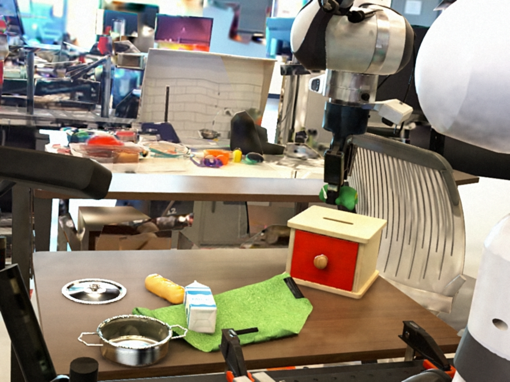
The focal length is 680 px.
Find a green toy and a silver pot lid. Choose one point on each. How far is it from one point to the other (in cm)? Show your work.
Green toy: pixel (349, 199), depth ~ 115.7 cm
Silver pot lid: pixel (87, 289), depth ~ 107.4 cm
Offset across the image ~ 44.8 cm
Depth offset = 115.7 - 107.4 = 8.3 cm
Distance = sqrt(offset across the image**2 + depth offset**2) = sqrt(44.8**2 + 8.3**2) = 45.6 cm
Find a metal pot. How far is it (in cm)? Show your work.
Position in the image: (115, 341)
Edge pixels: (78, 340), (168, 340)
Size in pixels = 168 - 78 = 90 px
Real size ~ 11.4 cm
Distance = focal length * real size / size in pixels = 680 * 11.4 / 90 = 86.1 cm
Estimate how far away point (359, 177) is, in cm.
180.2
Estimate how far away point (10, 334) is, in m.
0.598
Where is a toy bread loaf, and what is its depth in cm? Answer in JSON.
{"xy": [175, 292], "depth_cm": 106.1}
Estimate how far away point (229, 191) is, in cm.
129.2
